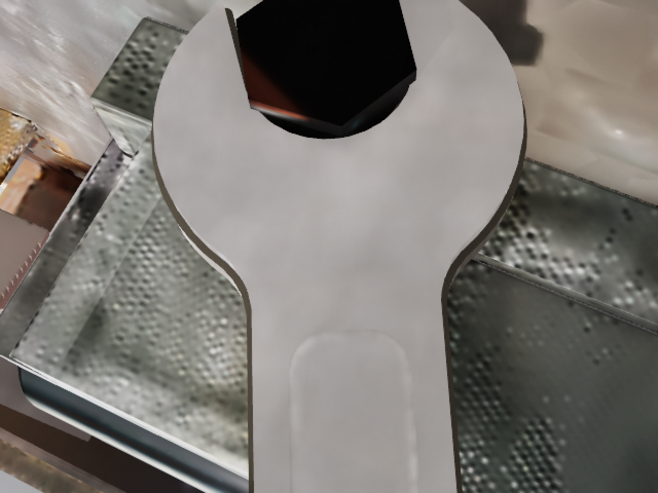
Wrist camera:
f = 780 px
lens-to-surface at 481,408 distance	21.9 cm
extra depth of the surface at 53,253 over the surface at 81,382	5.6 cm
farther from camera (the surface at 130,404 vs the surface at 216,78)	the surface at 130,404
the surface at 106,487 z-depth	39.8 cm
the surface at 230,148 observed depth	10.6 cm
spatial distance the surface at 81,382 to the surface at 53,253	7.3 cm
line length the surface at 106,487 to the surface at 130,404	19.8 cm
